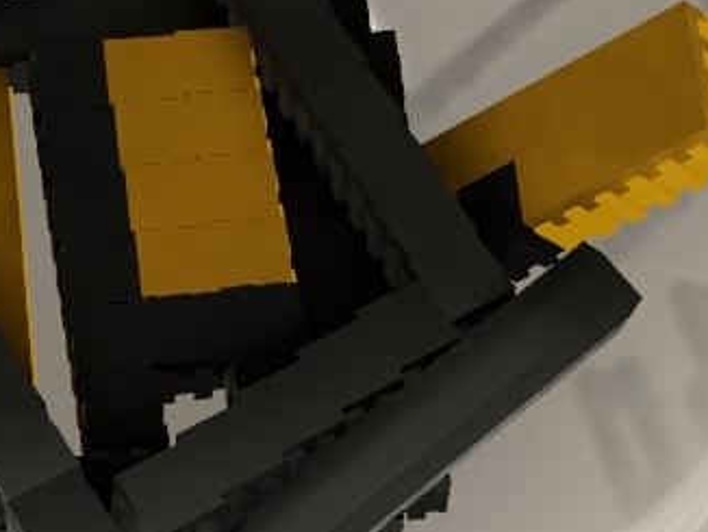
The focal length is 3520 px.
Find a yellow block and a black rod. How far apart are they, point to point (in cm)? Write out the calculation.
Yellow block: at (539, 183), depth ≈ 29.7 cm
Black rod: at (546, 352), depth ≈ 28.6 cm
Difference in the image plane ≈ 1.4 cm
Depth difference = 29.7 - 28.6 = 1.1 cm
Distance = √(difference in the image plane² + depth difference²) = √(1.4² + 1.1²) = 1.8 cm
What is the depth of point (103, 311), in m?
0.296
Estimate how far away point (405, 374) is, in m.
0.288
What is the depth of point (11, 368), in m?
0.285
